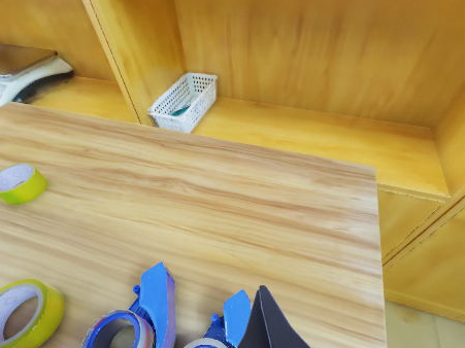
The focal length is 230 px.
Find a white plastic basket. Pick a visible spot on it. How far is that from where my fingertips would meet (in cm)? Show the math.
Where the fingertips would meet: at (261, 298), depth ≈ 10.8 cm
White plastic basket: at (186, 125), depth ≈ 69.8 cm
Forward = object depth - fingertip depth = 69.8 - 10.8 = 59.0 cm
Right of the fingertips ≈ -17.4 cm
Down from the fingertips ≈ -27.6 cm
Distance = √(forward² + right² + down²) = √(59.0² + (-17.4)² + (-27.6)²) = 67.4 cm
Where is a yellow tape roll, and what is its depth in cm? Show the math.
Location: (38, 184)
Edge pixels: (2, 168), (32, 199)
Size in the image = √((32 - 2)² + (199 - 168)²) = 43 px
True size ≈ 10.3 cm
Depth = focal length · true size / size in the image = 230 · 10.3 / 43 = 55.1 cm
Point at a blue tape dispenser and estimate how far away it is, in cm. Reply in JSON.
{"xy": [161, 296], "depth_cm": 32.9}
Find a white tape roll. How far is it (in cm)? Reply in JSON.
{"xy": [206, 340], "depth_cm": 31.3}
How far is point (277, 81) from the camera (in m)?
0.772
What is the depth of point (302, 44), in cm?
67.0
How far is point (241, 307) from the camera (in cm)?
31.6
